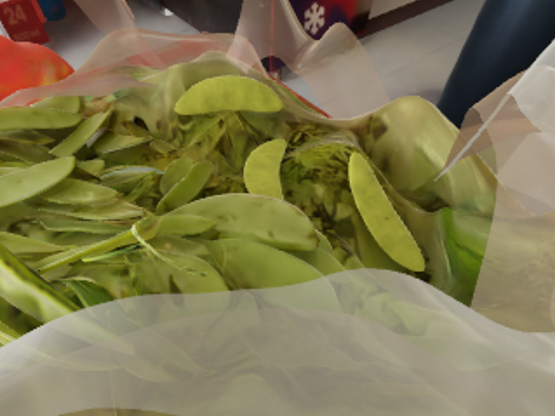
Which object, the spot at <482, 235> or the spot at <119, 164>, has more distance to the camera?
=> The spot at <482, 235>.
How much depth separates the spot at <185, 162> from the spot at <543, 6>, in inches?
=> 11.3 inches.
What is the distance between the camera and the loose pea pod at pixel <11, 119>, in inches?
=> 7.3 inches.
